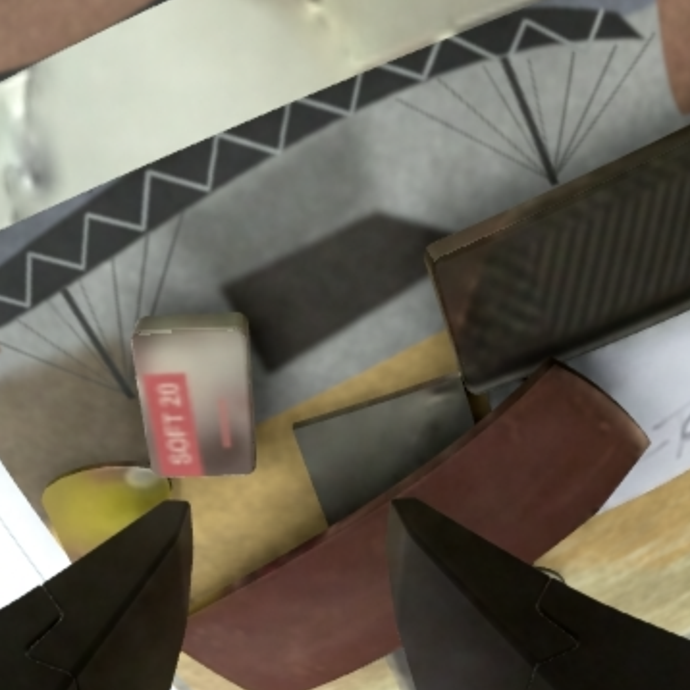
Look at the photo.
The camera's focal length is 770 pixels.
The depth gap between point 610,83 and the farther point 291,413 is 23 mm.
Measured from the camera, the eraser at 211,351 is 134 mm away.
Comparing how far point 482,211 and point 266,677 are from the camera, the nearer is point 482,211.
The depth of the silver metal ruler at 12,130 is 120 mm.
Out of point 147,47 and point 18,662, the one further from the camera is point 147,47.
The vector from the eraser at 211,351 to the silver metal ruler at 12,130 has a length of 52 mm.
